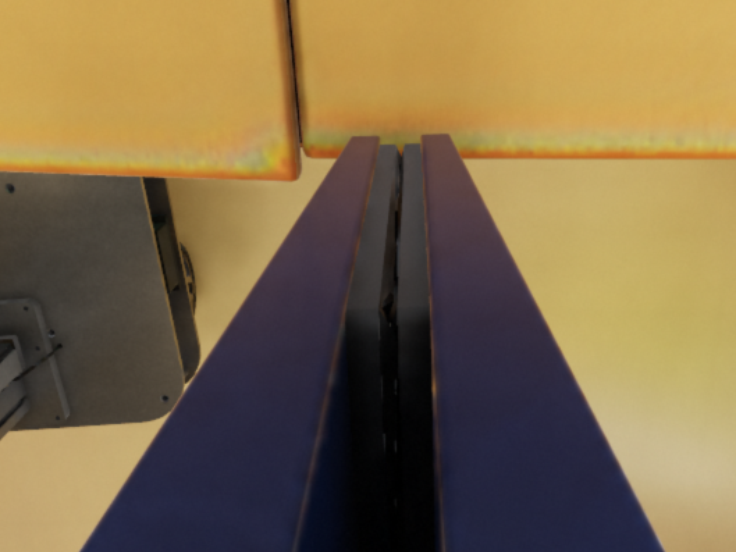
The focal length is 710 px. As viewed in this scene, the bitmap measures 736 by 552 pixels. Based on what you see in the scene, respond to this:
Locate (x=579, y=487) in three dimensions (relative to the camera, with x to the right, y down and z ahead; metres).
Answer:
(0.008, 0.008, 0.025)

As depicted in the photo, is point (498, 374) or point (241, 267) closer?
point (498, 374)

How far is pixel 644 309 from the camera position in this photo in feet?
4.419

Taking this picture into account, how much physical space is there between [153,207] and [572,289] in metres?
0.767

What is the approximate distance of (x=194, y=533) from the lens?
0.081 ft

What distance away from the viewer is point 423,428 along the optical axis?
43 mm

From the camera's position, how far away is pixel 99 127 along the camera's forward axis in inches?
3.97

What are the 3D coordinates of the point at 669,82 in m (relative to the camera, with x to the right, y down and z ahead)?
(0.041, -0.027, 0.095)

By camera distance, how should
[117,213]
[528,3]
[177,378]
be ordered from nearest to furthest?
[528,3], [117,213], [177,378]

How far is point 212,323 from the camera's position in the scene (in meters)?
1.412

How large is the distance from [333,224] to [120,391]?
107.4 cm

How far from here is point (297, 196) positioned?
1.307 m

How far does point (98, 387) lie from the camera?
1.056 m

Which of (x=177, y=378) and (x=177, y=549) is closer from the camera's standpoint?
(x=177, y=549)

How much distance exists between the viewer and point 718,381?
1395 millimetres

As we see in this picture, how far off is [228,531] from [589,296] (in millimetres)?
1388

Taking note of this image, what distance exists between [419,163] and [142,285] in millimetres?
966

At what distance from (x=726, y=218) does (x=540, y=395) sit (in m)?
1.406

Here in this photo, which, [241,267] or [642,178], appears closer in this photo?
[642,178]

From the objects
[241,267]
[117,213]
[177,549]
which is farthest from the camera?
[241,267]

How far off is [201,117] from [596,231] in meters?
1.278

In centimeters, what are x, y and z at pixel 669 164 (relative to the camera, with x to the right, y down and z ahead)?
(54.1, -19.9, 124.1)

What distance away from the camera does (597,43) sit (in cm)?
9.3
